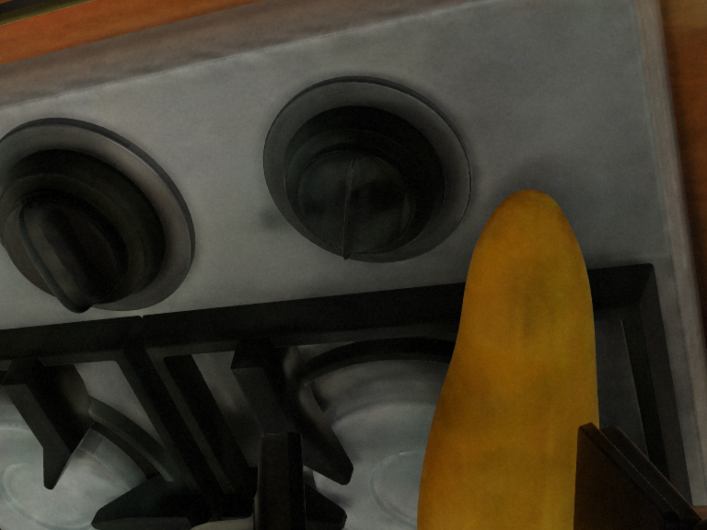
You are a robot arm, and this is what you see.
Say how far the spot at (95, 91) is from the stove knob at (355, 199). 72 mm
The stove knob at (355, 199) — depth? 206 mm
Is the distance from the camera to the spot at (6, 310) smaller than the distance from the camera to the spot at (95, 91)? Return a boolean. false
Please compute the straight-line distance between the spot at (6, 310) and the spot at (77, 500). 81 mm
Give me the depth of the spot at (77, 500). 324 mm
what is distance of the spot at (626, 440) to the camera 160 mm
Can you estimate how far the spot at (264, 396) is from the spot at (631, 237)? 101 mm
